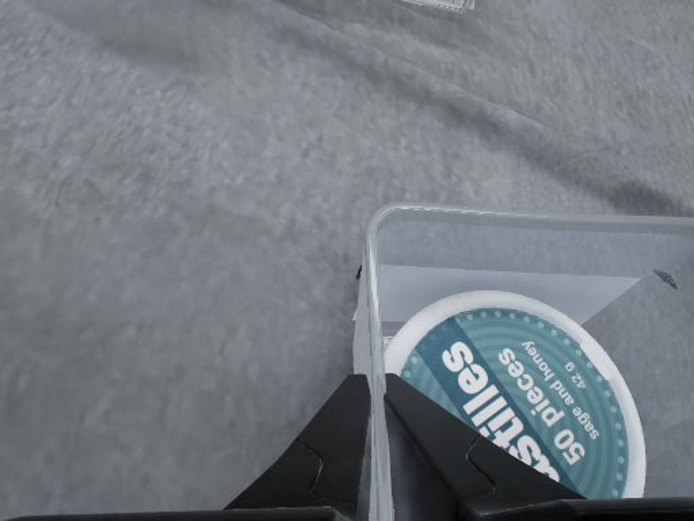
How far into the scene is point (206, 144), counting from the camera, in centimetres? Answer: 20.4cm
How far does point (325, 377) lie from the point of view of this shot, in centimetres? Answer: 17.4cm
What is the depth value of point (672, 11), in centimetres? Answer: 28.4cm
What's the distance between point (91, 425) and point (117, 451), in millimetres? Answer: 12mm
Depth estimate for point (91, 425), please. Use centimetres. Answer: 15.5cm
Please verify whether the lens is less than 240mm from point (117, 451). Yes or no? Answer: yes
